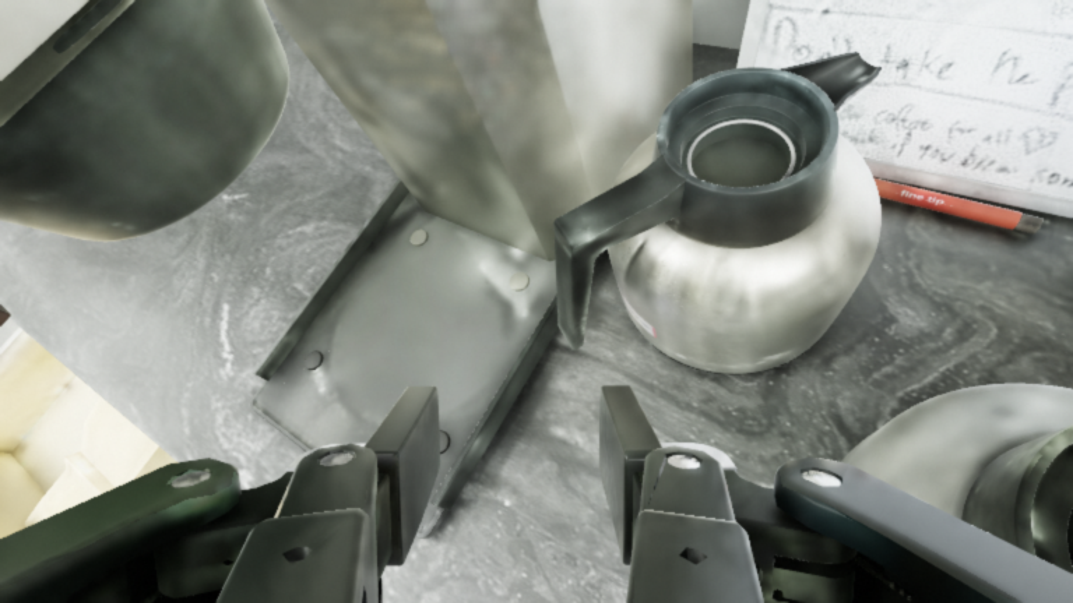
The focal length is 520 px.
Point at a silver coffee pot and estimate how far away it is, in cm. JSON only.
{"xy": [730, 166], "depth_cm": 30.6}
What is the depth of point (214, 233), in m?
0.592
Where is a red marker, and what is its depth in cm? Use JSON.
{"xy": [931, 201], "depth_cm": 38.5}
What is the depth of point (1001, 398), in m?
0.232
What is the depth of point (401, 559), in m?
0.091
